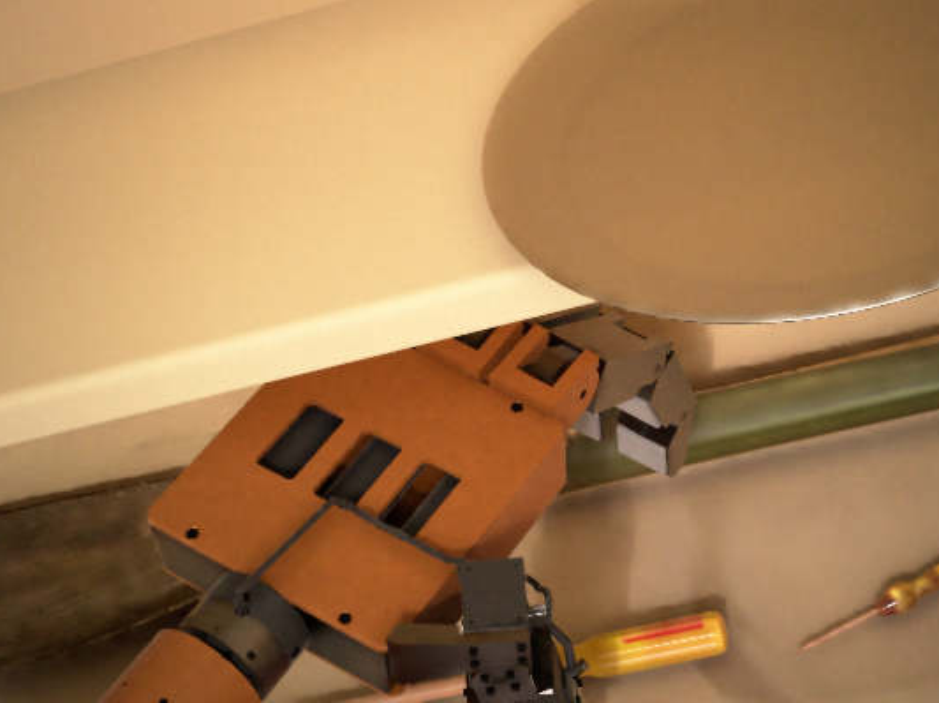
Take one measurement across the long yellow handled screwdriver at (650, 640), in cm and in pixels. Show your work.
True size ≈ 2.0 cm
Endpoints: (647, 623), (655, 667)
Size in pixels = √((655 - 647)² + (667 - 623)²) = 45 px
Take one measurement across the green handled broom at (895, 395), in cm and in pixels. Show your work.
True size ≈ 3.4 cm
Endpoints: (886, 352), (901, 419)
Size in pixels = √((901 - 886)² + (419 - 352)²) = 69 px
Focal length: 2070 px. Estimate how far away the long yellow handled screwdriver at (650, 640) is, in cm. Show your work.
Depth = focal length × true size / size in pixels = 2070 × 2.0 / 45 = 92.0 cm
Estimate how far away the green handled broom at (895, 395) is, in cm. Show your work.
Depth = focal length × true size / size in pixels = 2070 × 3.4 / 69 = 102.0 cm
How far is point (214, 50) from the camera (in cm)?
93.2
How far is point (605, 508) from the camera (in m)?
1.056
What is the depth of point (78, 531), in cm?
106.1
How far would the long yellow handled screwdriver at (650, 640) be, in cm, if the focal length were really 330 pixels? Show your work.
Depth = focal length × true size / size in pixels = 330 × 2.0 / 45 = 14.7 cm
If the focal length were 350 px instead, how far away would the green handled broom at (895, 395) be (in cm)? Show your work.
Depth = focal length × true size / size in pixels = 350 × 3.4 / 69 = 17.2 cm
